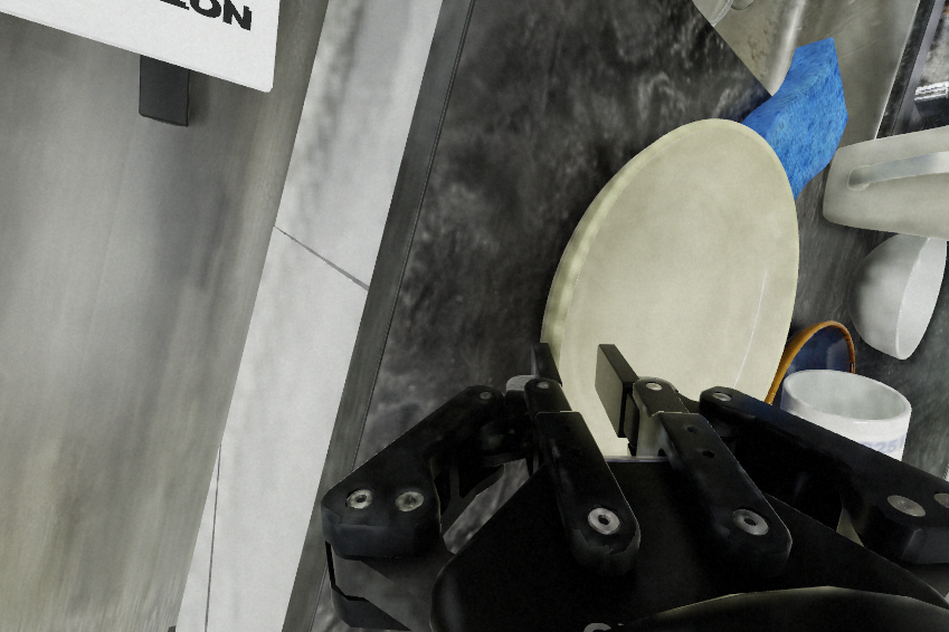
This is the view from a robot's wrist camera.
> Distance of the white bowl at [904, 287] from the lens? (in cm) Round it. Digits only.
37
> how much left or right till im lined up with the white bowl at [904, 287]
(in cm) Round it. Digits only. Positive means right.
35
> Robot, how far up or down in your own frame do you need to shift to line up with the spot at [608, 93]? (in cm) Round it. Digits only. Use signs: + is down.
-12
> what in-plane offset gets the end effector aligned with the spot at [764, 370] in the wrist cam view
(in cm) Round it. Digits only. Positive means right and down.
[16, 6]
